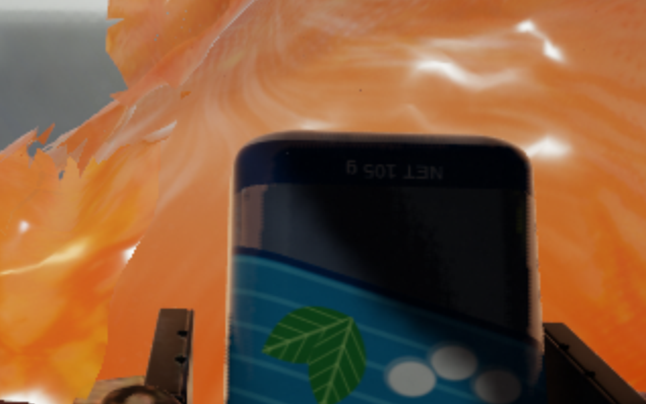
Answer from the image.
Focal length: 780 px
<question>Give the depth of the point at (470, 226) relative to the camera. Give it in centimetres.</question>
<answer>Approx. 14.5 cm</answer>
<question>What distance is the point at (374, 392) from the camera at? Give it in centimetres.</question>
<answer>Approx. 13.4 cm</answer>
<question>The point at (399, 386) is how far from the camera? Give it in centimetres.</question>
<answer>Approx. 13.5 cm</answer>
<question>Next, the distance between the point at (484, 309) and the point at (399, 386). Give it in centimetres.</question>
<answer>Approx. 2.1 cm</answer>
